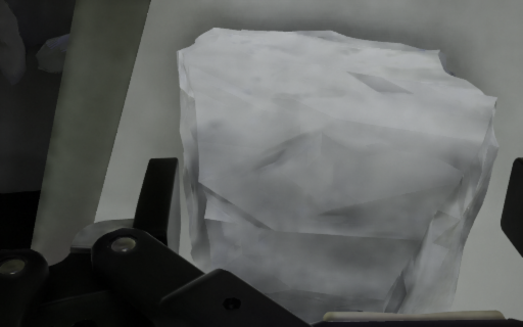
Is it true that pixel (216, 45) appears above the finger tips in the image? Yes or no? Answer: Yes.
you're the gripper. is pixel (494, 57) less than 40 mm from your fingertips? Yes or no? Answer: no
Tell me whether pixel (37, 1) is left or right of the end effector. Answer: Left.
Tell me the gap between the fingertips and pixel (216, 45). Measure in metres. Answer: 0.047 m.
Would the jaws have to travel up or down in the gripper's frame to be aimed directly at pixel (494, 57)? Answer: The gripper should go up.
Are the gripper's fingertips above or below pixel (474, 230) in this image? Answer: In the image, the gripper's fingertips are above pixel (474, 230).
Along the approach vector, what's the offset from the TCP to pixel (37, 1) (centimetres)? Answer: Still 25.7 cm.
